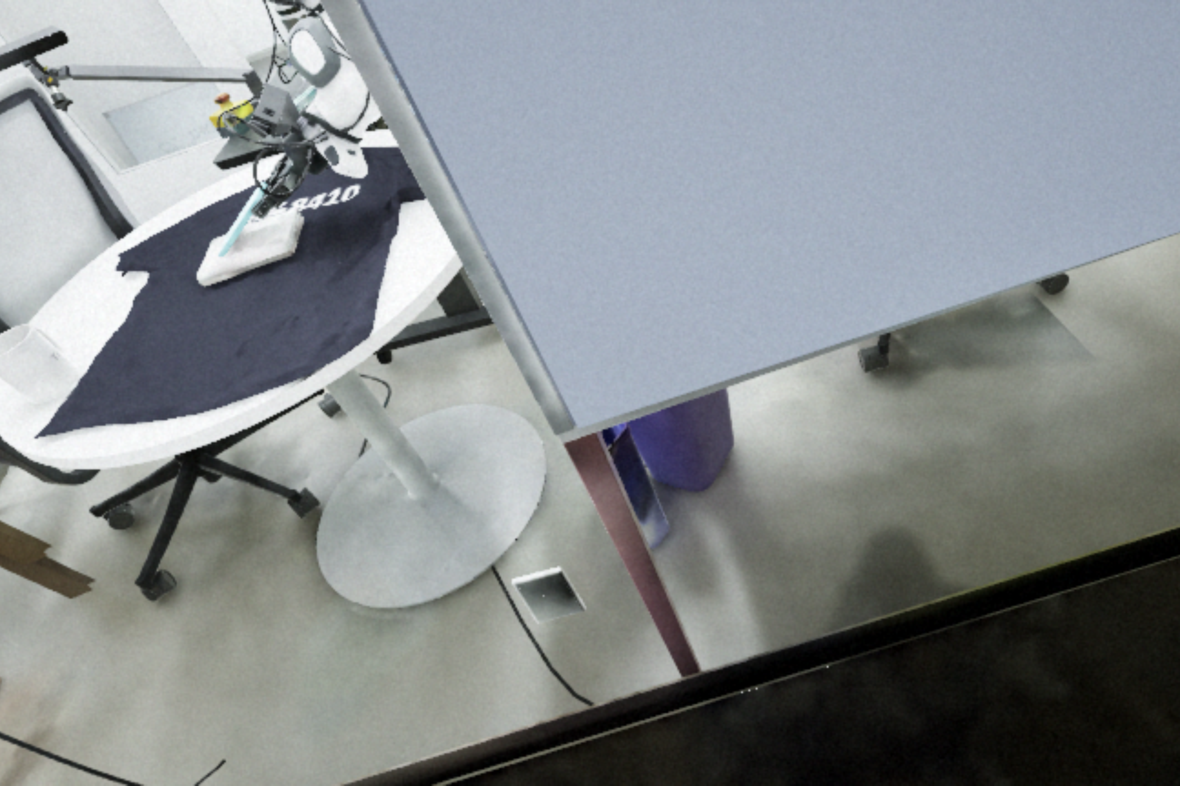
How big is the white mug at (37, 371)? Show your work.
True size ~ 12.7 cm
Endpoints: (1, 335), (60, 394)
Size in the image = sqrt((60 - 1)**2 + (394 - 335)**2) = 83 px
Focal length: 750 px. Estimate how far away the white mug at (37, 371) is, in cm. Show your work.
Depth = focal length * true size / size in the image = 750 * 12.7 / 83 = 114.8 cm
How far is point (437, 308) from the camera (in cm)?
246.1
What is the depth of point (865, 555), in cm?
146.3
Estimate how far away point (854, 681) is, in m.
1.304
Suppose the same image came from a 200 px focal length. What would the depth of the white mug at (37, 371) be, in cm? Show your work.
Depth = focal length * true size / size in the image = 200 * 12.7 / 83 = 30.6 cm
